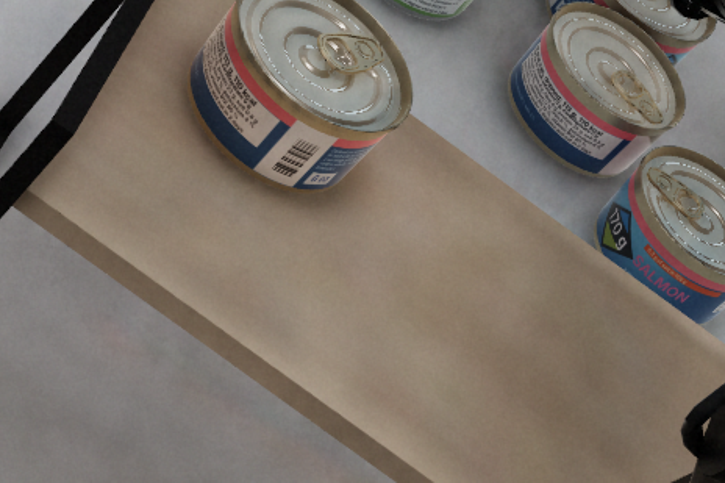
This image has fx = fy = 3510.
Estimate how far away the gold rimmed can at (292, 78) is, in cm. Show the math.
Real size ~ 8.1 cm
Endpoints: (226, 13), (367, 153)
Size in the image = sqrt((367 - 226)**2 + (153 - 13)**2) = 199 px
Depth = focal length * real size / size in the image = 3510 * 8.1 / 199 = 142.9 cm
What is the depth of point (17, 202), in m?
1.349
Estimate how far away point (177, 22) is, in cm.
146.8
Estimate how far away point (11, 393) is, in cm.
147.7
